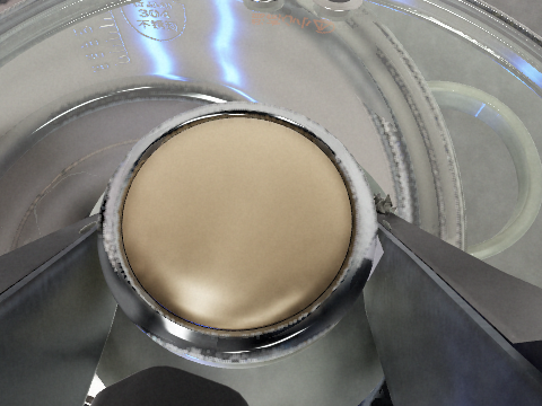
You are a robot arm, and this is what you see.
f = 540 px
- please estimate depth for pixel column 477, row 6
- Maybe 0.171 m.
- How far from the camera would you say pixel column 396, row 299 is?
- It's about 0.081 m away.
- How far does pixel column 296, row 221 lie from the point of view of this shot?
- Estimated at 0.083 m.
- Range to pixel column 18, row 372?
- About 0.066 m.
- Find the depth of pixel column 303, row 263.
- Close to 0.081 m.
